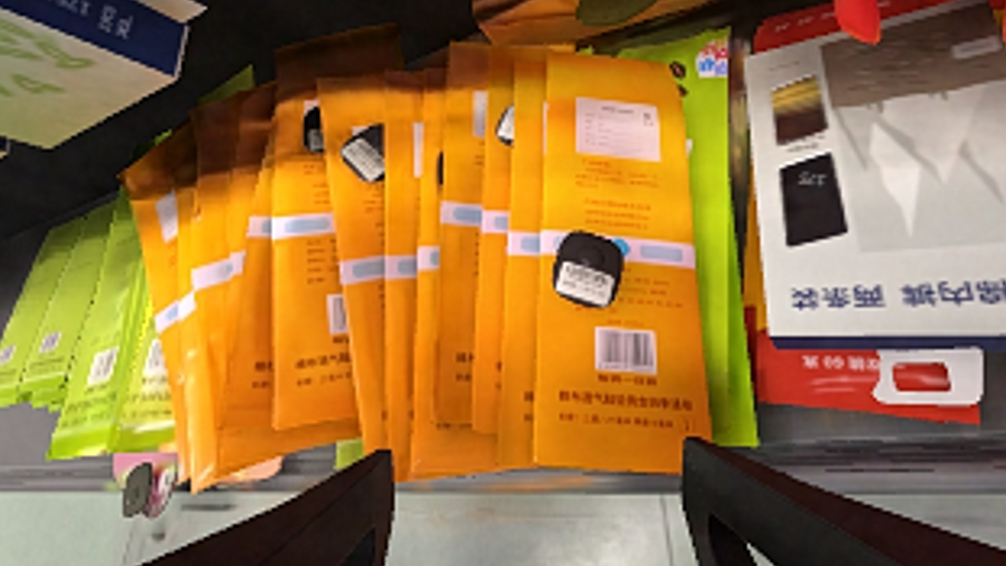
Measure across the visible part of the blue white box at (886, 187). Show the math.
Actual size ~ 22.5 cm
Edge pixels: (828, 36), (971, 403)
Size in the image = sqrt((971 - 828)**2 + (403 - 36)**2) = 394 px
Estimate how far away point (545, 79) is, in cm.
41.9
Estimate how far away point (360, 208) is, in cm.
38.1
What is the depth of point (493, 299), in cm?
33.6
